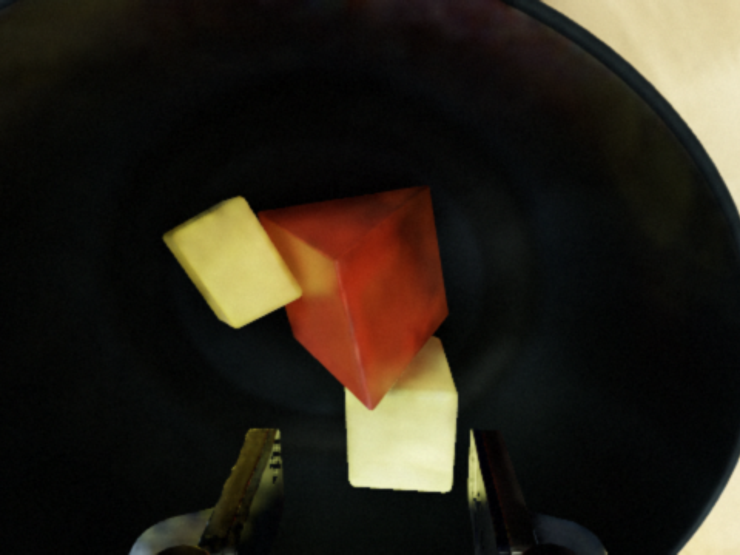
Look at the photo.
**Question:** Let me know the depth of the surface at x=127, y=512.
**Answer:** 6.6 inches.

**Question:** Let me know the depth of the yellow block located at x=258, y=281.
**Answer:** 5.7 inches.

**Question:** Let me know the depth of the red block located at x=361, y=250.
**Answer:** 5.0 inches.

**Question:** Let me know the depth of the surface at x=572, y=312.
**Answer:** 6.2 inches.

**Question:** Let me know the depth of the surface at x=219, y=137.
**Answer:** 5.9 inches.

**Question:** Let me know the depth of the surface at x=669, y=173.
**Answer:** 3.9 inches.

